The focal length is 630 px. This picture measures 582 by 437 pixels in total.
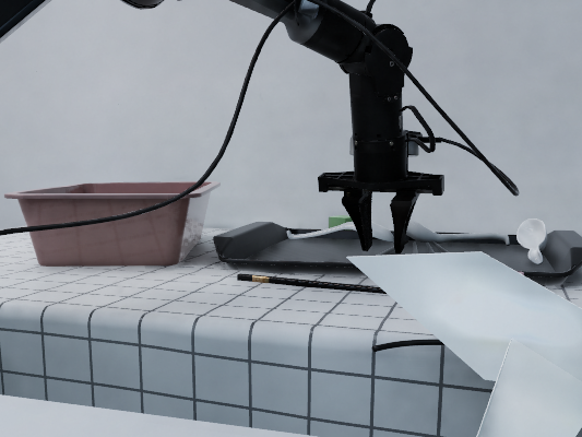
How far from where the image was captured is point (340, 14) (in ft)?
2.00

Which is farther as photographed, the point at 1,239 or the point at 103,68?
the point at 103,68

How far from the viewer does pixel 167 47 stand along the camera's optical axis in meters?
1.13

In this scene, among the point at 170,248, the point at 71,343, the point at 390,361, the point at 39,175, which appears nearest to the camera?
the point at 390,361

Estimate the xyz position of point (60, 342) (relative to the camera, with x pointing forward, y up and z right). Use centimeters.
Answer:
(53.7, -10.6, -19.7)

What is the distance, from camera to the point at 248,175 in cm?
110.9

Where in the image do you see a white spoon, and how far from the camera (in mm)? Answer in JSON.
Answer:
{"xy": [527, 236], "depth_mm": 871}

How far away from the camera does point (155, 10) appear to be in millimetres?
1130

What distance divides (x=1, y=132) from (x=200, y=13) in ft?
1.58

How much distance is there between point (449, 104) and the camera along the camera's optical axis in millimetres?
1002

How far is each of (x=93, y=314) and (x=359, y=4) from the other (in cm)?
71.1

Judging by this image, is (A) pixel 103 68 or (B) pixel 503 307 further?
(A) pixel 103 68

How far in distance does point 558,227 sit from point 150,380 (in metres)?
0.70

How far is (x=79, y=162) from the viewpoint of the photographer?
1.21m

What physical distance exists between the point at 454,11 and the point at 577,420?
76.0 cm

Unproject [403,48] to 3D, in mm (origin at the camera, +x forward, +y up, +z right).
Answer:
(673, 179, 118)

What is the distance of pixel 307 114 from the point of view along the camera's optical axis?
1.07 meters

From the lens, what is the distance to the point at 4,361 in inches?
22.02
